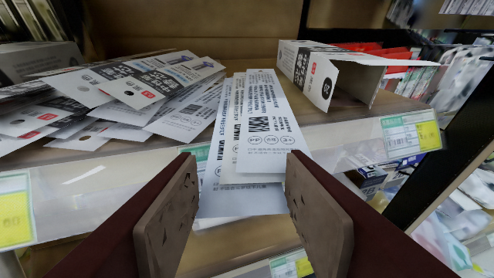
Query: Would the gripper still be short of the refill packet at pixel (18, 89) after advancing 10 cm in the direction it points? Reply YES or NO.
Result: NO
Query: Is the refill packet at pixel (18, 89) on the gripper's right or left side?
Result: Left
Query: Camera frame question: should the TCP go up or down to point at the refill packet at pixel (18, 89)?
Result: Up
